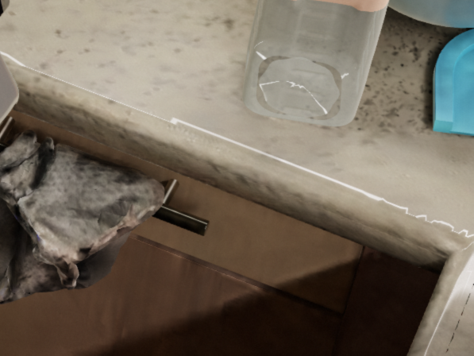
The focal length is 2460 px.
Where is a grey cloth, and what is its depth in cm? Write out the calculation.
Position in the image: (77, 226)
Opposite edges: (34, 293), (86, 152)
Apparent size = √((86 - 34)² + (293 - 152)²) = 150 px
Actual size ≈ 11.6 cm
Distance = focal length · actual size / apparent size = 2460 · 11.6 / 150 = 190.2 cm
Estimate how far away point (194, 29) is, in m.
1.780
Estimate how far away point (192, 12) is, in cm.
179.1
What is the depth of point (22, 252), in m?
1.815
